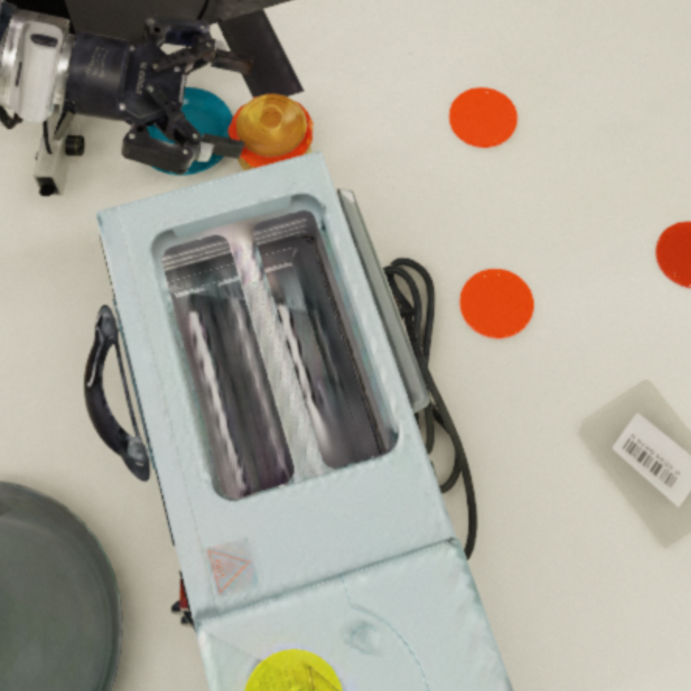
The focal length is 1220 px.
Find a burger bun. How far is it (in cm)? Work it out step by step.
Pixel: (285, 128)
Opposite edges: (236, 125), (306, 125)
Apparent size = 306 - 236 = 70 px
Real size ≈ 6.4 cm
Depth = focal length · real size / apparent size = 1220 · 6.4 / 70 = 111.5 cm
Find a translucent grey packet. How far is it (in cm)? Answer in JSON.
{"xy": [671, 484], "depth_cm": 99.8}
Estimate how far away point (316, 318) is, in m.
0.979
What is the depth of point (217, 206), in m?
0.921
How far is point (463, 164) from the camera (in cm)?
117.2
